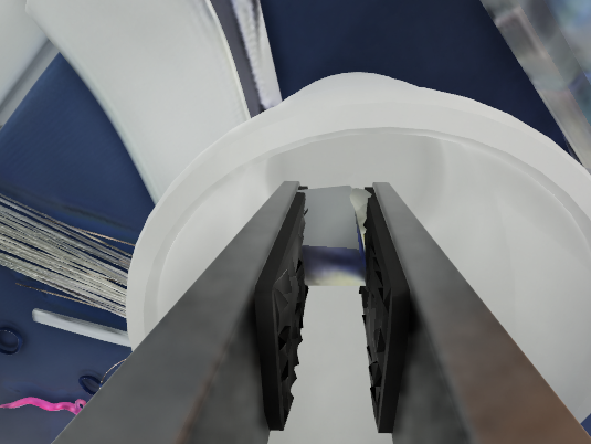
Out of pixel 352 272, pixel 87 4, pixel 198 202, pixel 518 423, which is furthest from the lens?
pixel 87 4

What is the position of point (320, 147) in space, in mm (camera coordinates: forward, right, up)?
(143, 12, 33)

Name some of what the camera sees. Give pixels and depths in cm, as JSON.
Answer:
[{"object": "white strip", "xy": [41, 315], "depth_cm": 20.0}, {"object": "pink wavy strand", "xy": [53, 408], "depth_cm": 24.2}]

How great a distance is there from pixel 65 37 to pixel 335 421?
16.6cm

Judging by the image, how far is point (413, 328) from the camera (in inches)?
1.22

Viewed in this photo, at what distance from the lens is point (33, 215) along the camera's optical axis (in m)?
0.184

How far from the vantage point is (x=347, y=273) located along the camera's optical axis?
6.1cm

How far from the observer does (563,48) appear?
3.62 inches

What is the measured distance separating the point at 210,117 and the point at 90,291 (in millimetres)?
130

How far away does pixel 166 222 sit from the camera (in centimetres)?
4.0

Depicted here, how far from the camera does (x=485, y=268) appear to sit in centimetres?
7.7

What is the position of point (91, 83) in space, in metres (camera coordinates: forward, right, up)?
(0.145, -0.084, 0.058)

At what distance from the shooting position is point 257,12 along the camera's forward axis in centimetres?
13.1

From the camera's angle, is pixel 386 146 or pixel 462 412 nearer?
pixel 462 412

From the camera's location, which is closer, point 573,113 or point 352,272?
point 352,272

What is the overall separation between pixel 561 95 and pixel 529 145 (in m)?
0.104

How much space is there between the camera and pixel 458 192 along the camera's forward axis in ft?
0.343

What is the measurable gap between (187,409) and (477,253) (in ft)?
0.282
